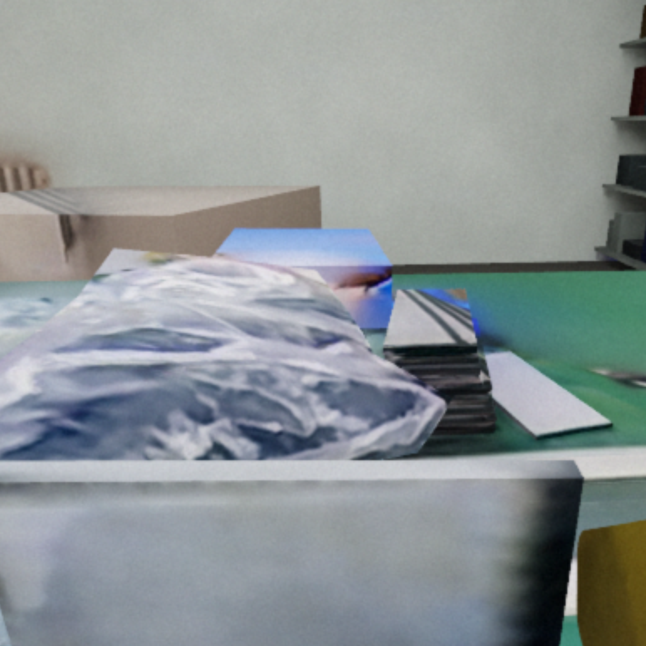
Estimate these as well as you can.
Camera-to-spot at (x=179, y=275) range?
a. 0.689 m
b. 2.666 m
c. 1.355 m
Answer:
a. 0.689 m
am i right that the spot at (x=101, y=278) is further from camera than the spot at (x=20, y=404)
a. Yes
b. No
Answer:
a. Yes
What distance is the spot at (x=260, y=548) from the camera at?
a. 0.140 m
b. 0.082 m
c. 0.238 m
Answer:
b. 0.082 m
